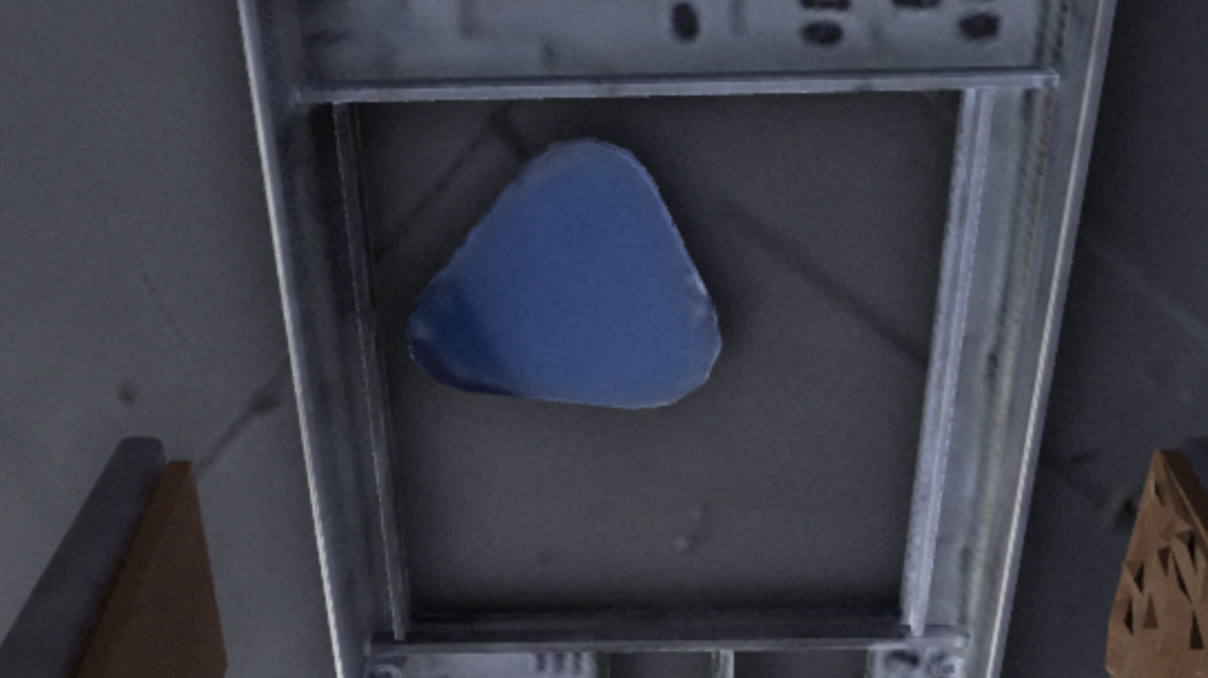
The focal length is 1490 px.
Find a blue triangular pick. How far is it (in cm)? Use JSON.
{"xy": [528, 324], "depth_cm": 14.6}
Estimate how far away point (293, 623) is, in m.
0.171
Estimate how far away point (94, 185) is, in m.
0.141
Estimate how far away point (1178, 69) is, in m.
0.135
